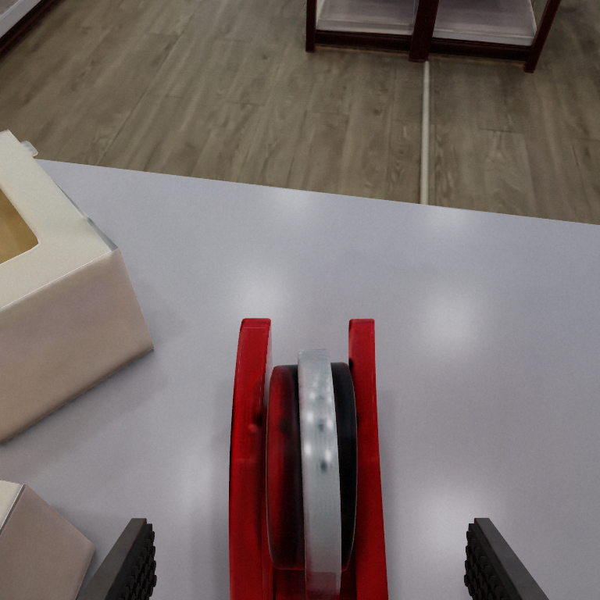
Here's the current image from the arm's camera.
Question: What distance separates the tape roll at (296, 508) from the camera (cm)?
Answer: Along the camera's viewing axis, the tape roll at (296, 508) is 17 centimetres out.

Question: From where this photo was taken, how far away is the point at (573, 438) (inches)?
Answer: In camera coordinates, the point at (573, 438) has a depth of 11 inches.

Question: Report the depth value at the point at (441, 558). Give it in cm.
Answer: The point at (441, 558) lies at roughly 25 centimetres from the camera.

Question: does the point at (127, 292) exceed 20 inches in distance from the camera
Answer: No.

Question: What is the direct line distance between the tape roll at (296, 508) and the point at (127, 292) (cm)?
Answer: The tape roll at (296, 508) and the point at (127, 292) are 16 centimetres apart.

